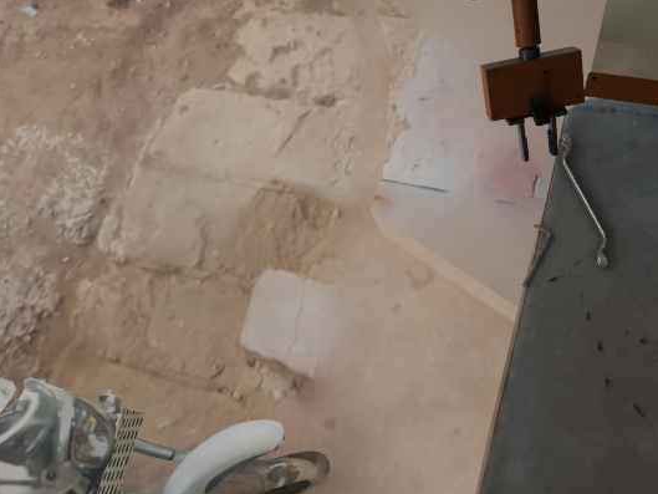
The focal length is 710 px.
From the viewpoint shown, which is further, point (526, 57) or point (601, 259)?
point (601, 259)

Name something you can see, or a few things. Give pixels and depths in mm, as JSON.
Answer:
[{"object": "silver offset ring spanner", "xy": [566, 143], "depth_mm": 1298}]

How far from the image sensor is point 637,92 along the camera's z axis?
6.961 feet

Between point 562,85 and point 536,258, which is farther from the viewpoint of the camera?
point 536,258

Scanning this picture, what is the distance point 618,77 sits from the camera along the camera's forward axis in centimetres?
215.3

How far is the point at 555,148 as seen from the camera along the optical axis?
3.930 feet

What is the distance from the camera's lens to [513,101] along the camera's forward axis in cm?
115.5

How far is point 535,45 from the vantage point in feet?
3.68

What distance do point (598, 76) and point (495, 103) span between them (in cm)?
120.1

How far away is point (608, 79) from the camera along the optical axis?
2160 millimetres

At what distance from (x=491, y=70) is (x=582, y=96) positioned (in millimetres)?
161

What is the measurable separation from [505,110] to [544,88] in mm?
70

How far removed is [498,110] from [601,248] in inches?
12.18

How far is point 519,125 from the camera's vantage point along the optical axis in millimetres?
1184

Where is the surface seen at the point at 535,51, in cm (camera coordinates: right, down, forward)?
(33.5, -31.5, 112.9)

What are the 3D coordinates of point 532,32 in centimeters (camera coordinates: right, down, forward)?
(32.7, -34.1, 111.4)

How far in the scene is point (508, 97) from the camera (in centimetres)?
115.3
